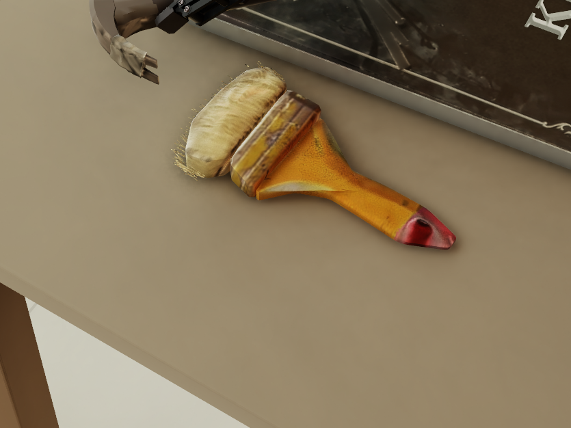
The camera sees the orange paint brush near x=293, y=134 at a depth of 1064 millimeters.
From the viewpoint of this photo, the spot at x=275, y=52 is 1125 millimeters away.
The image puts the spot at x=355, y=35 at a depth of 1120 millimeters.
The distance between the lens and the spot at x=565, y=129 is 1065 millimeters.
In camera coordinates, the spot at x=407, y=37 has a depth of 1119 millimeters.
